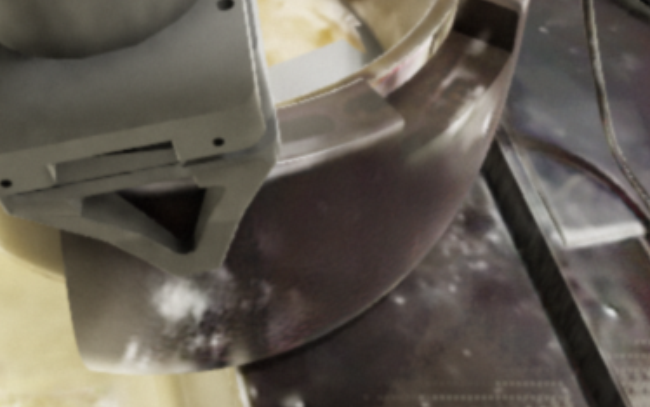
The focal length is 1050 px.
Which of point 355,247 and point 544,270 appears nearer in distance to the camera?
point 355,247

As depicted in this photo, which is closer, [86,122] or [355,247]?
[86,122]

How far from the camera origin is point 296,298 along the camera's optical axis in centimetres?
34.2

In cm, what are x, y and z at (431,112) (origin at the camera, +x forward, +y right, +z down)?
(33.0, 3.4, -2.9)

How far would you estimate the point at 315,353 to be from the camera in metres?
0.39

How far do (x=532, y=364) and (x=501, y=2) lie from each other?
139mm

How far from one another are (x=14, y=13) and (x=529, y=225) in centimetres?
25.7

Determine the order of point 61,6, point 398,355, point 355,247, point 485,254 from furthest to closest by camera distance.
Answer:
point 485,254, point 398,355, point 355,247, point 61,6

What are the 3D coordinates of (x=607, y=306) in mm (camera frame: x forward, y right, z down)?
(393, 105, 38)

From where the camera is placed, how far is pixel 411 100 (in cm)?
33.3

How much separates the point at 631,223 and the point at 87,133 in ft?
0.88

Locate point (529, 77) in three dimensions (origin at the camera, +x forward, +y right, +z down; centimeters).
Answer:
(46.4, 9.0, -5.6)

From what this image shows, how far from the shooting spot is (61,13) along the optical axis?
0.21 metres

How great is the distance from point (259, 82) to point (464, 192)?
0.16m

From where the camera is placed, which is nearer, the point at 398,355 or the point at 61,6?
the point at 61,6

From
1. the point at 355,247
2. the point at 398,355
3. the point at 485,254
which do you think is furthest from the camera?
the point at 485,254

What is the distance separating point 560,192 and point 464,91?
10.5cm

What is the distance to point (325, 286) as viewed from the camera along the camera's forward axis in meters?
0.34

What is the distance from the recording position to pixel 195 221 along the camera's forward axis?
0.30 meters

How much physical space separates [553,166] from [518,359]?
3.33 inches

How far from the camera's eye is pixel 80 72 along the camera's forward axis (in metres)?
0.22

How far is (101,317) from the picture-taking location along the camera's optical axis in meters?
0.33

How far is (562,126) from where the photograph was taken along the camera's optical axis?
17.63 inches
